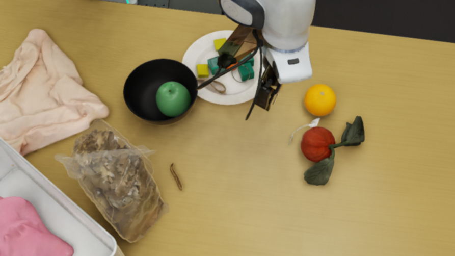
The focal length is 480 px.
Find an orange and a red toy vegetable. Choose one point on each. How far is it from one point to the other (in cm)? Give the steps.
Orange: pixel (325, 100), depth ~ 111.8 cm
Red toy vegetable: pixel (312, 142), depth ~ 105.6 cm
Gap in the image plane ~ 10.4 cm
Depth gap = 111.8 - 105.6 = 6.2 cm
Total distance = sqrt(gap in the image plane**2 + depth gap**2) = sqrt(10.4**2 + 6.2**2) = 12.1 cm
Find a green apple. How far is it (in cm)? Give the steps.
Location: (174, 100)
Edges: (160, 111), (184, 86)
Apparent size = sqrt((184 - 160)**2 + (111 - 86)**2) = 35 px
Real size ~ 8.0 cm
Distance from the camera = focal length * real size / apparent size = 480 * 8.0 / 35 = 109.7 cm
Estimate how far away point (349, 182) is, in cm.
109.4
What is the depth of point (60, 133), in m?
1.10
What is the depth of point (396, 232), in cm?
104.7
